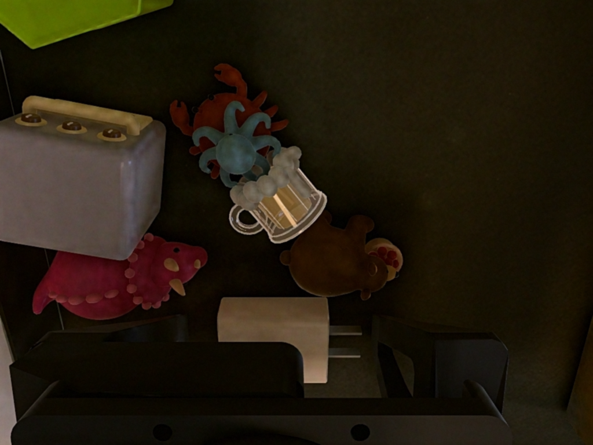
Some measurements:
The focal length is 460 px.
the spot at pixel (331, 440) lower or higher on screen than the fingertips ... lower
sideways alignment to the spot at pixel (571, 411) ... right 13.5 centimeters
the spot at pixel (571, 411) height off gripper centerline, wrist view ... down 4.4 centimeters
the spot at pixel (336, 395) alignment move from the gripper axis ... right 2.6 centimeters, then down 4.0 centimeters
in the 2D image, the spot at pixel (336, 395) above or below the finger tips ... below
